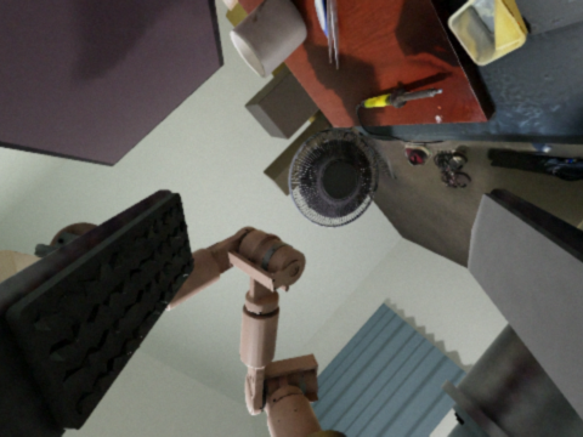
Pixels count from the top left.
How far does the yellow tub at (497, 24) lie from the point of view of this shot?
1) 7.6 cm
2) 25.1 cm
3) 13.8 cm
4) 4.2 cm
2)
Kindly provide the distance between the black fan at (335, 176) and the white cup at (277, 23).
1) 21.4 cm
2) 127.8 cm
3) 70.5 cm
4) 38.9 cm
3)
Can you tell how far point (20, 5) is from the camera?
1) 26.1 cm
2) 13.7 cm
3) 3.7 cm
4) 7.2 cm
1)
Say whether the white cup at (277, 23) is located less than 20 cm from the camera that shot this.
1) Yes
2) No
2)
